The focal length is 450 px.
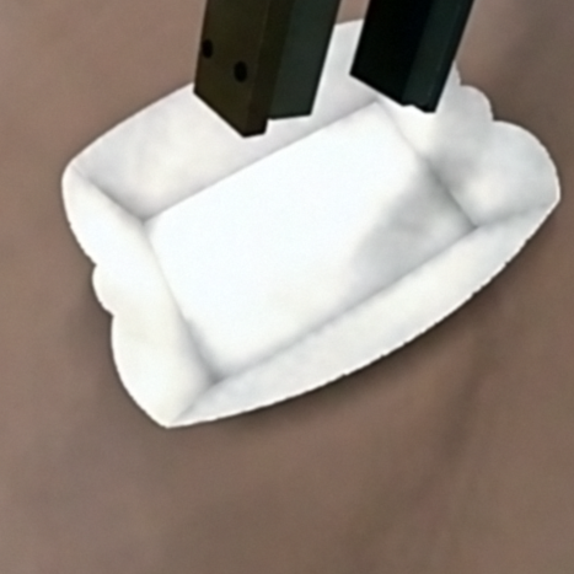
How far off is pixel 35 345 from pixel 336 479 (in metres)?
0.125

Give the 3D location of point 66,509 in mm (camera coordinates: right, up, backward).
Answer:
(-83, -90, -148)

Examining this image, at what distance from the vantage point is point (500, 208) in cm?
14.8

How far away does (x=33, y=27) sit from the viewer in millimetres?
217

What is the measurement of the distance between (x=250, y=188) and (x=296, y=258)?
0.113ft

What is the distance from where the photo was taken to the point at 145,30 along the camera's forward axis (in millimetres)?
205

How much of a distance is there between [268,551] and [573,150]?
0.201m

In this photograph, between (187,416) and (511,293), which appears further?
(511,293)

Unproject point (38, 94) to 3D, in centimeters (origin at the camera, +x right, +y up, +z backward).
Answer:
(-13.5, 9.6, -20.1)

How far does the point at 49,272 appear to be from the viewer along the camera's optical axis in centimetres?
17.3

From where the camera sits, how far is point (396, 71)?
0.090 metres

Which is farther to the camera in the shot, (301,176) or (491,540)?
(301,176)

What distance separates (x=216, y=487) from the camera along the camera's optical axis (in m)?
0.148

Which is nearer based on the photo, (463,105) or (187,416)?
(187,416)

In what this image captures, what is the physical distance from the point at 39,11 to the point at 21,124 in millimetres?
97

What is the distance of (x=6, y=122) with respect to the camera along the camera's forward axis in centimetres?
19.8

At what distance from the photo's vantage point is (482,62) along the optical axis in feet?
0.596

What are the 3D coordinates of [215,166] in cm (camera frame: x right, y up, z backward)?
(-2.8, 4.7, -17.2)

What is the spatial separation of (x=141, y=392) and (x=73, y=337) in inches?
2.51

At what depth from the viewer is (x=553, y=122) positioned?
170 mm

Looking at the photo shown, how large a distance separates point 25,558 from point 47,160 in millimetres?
178
